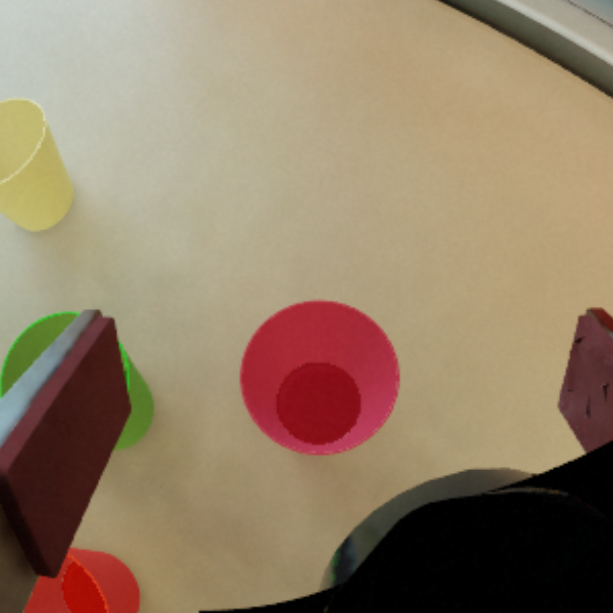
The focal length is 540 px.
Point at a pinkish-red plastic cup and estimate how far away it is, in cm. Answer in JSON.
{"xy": [290, 390], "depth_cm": 32.8}
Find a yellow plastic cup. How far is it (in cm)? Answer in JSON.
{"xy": [9, 181], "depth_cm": 30.2}
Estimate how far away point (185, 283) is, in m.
0.36
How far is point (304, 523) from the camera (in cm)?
29.5
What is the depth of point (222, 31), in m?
0.46
